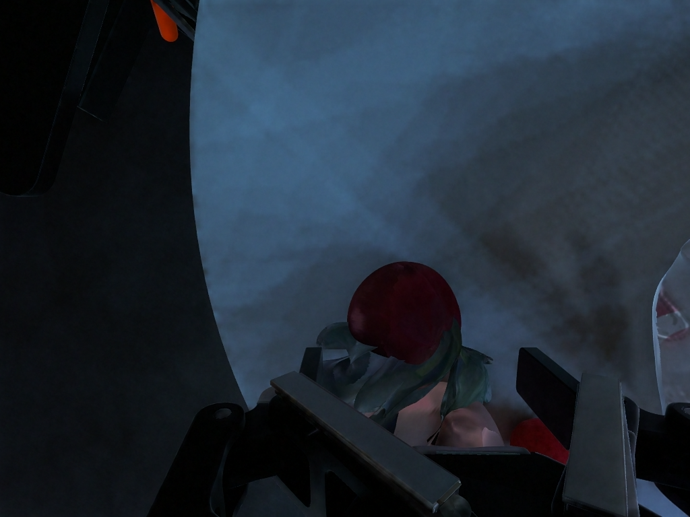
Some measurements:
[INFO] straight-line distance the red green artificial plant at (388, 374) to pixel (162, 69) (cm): 105.2
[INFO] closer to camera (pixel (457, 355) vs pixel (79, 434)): pixel (457, 355)
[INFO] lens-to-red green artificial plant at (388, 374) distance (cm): 19.9
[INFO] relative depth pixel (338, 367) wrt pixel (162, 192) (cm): -78.2
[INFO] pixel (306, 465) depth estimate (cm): 10.7
